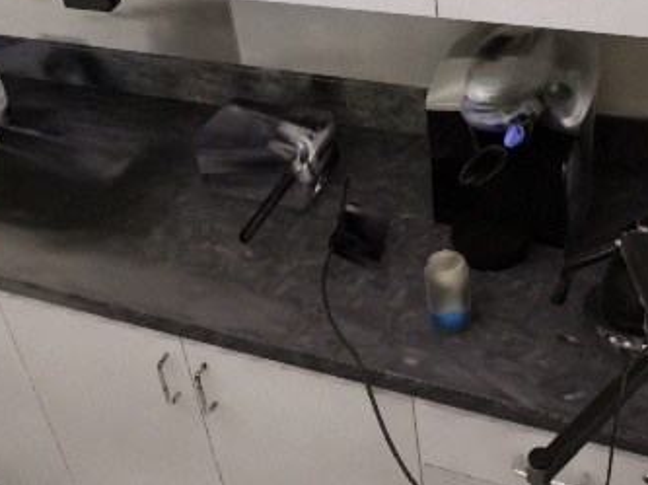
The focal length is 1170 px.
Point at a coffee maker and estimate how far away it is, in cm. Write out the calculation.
Pixel: (501, 139)
Endpoints: (428, 136), (593, 146)
Span in pixels = √((593 - 428)² + (146 - 136)²) = 165 px
True span ≈ 26.2 cm
Depth = focal length · true span / span in pixels = 1170 · 26.2 / 165 = 185.8 cm
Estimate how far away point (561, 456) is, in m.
1.251
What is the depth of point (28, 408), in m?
2.494
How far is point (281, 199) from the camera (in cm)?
216.0
